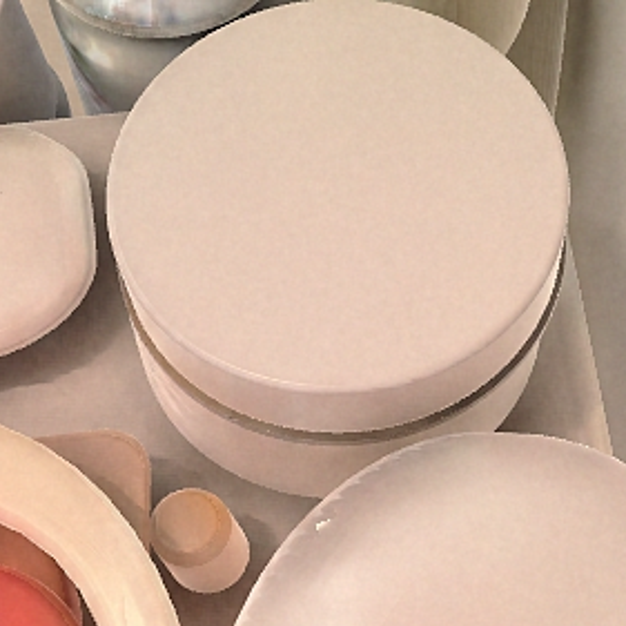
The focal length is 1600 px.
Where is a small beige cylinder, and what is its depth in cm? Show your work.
Position in the image: (201, 522)
Edges: (166, 565), (231, 516)
Apparent size = sqrt((231 - 166)**2 + (565 - 516)**2) = 81 px
True size ~ 1.1 cm
Distance = focal length * true size / apparent size = 1600 * 1.1 / 81 = 21.7 cm
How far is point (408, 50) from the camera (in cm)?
22.9
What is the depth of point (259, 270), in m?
0.21
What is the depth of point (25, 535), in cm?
20.8
